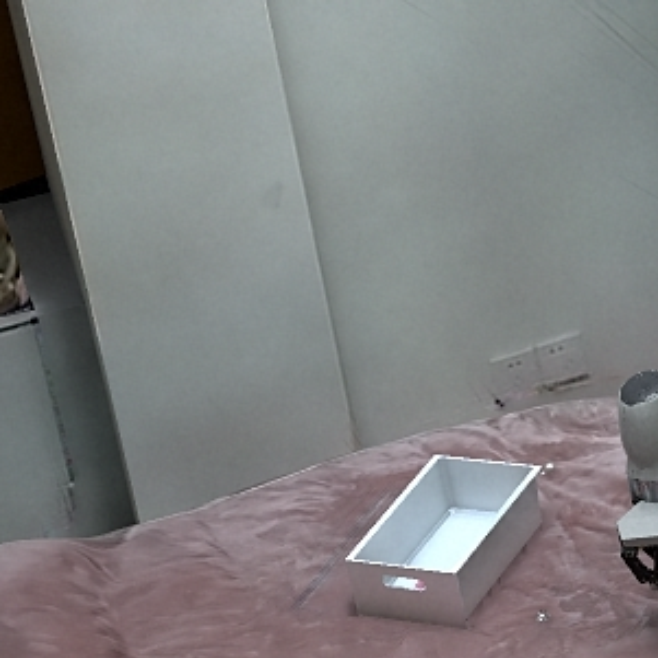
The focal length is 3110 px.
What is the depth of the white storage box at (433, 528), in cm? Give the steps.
Actual size ≈ 19.6 cm
Edges: (395, 501), (500, 575)
Size in pixels = √((500 - 395)² + (575 - 501)²) = 128 px
Distance from the camera = focal length × actual size / size in pixels = 3110 × 19.6 / 128 = 476.2 cm
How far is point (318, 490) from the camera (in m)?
4.861
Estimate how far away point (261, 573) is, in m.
4.680
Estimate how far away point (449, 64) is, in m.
5.354
